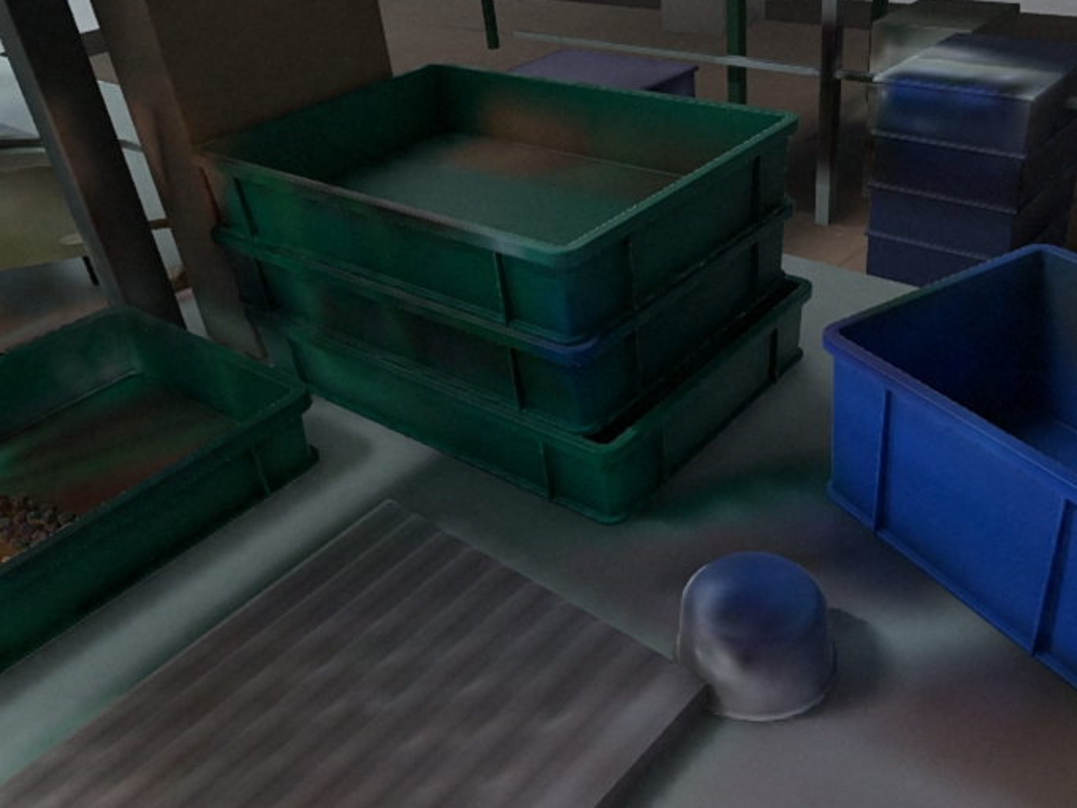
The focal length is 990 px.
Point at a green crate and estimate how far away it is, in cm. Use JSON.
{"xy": [133, 541], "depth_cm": 57.9}
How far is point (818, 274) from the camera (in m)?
0.840
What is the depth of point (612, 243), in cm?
52.2
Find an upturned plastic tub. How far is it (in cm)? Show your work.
Pixel: (783, 625)
Edge pixels: (754, 551), (754, 722)
Apparent size = 722 − 551 = 171 px
True size ≈ 8.1 cm
Depth = focal length × true size / apparent size = 990 × 8.1 / 171 = 46.9 cm
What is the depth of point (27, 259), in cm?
87.4
